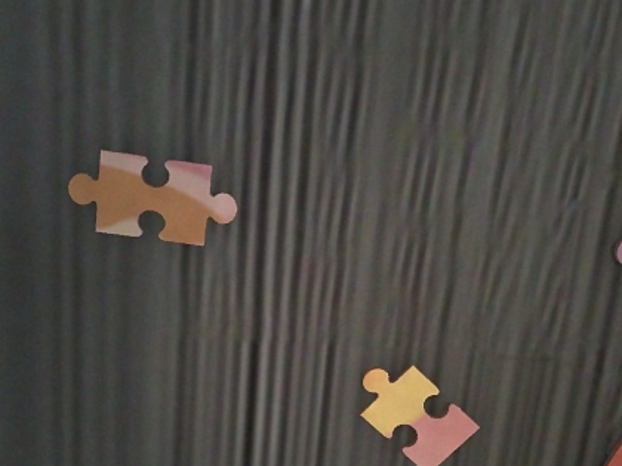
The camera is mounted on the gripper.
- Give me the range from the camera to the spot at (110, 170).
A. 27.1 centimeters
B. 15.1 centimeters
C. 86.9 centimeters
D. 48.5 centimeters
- B
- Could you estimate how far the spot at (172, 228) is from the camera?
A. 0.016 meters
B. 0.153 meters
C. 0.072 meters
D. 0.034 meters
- B
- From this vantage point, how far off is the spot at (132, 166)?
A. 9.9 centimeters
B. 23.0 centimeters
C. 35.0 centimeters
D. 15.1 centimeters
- D
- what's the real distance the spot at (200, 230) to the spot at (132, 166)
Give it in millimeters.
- 17 millimeters
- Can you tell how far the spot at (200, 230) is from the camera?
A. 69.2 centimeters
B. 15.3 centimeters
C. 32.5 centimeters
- B
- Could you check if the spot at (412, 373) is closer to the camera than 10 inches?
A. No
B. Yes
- B
